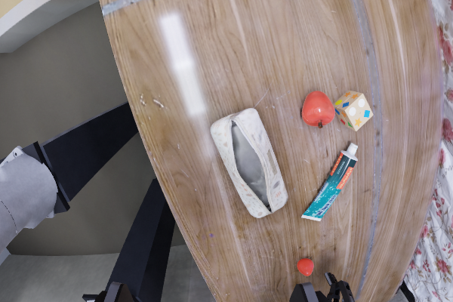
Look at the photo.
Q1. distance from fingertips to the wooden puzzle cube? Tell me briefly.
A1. 363 millimetres away.

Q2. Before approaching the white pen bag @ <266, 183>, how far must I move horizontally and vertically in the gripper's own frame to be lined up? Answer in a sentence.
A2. Move 96 millimetres right and 90 millimetres down.

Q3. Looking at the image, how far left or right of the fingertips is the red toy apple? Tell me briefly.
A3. Roughly 161 millimetres right for the red toy apple.

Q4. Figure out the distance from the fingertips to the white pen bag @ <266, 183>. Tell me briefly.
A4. My estimate: 298 millimetres.

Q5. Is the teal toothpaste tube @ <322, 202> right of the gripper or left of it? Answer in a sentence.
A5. The answer is right.

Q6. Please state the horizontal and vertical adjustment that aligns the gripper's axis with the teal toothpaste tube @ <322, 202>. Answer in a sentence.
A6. The gripper should go 226 millimetres right and 150 millimetres down.

